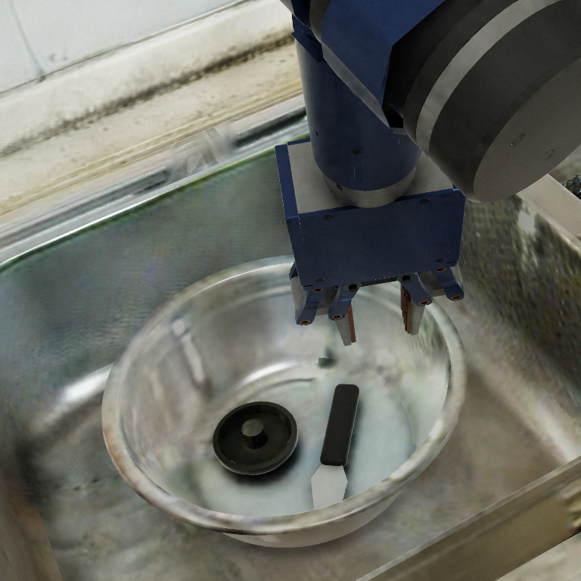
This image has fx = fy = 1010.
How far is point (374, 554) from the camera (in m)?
0.667
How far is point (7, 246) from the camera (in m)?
0.725
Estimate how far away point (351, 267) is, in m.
0.504
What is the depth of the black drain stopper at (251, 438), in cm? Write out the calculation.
True size: about 6.2 cm
Edge pixels: (214, 451), (296, 424)
Size in the image = sqrt((296 - 214)^2 + (451 - 424)^2) = 86 px
Distance = focal length * true size / size in the image = 1010 * 6.2 / 86 = 72.8 cm
